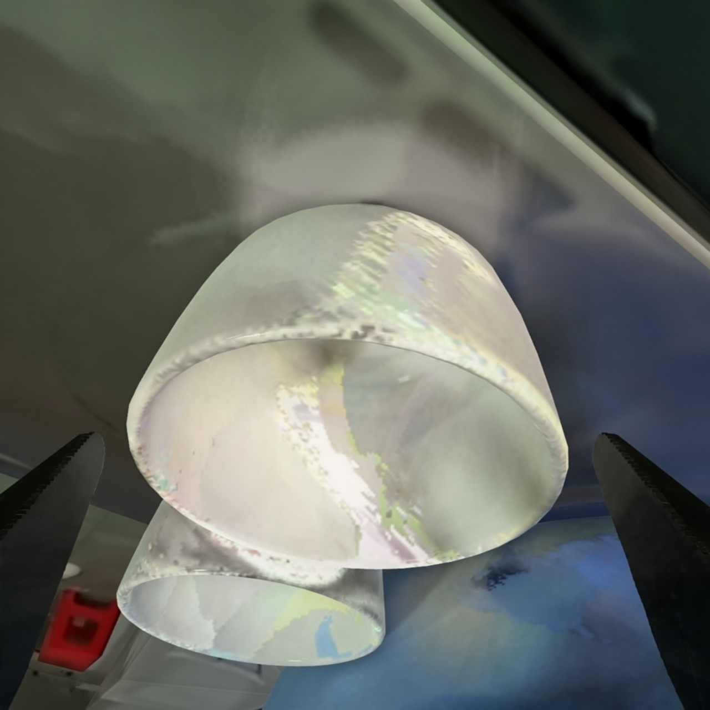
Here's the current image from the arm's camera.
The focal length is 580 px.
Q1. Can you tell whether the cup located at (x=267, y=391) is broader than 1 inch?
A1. yes

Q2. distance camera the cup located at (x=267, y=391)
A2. approx. 5.2 inches

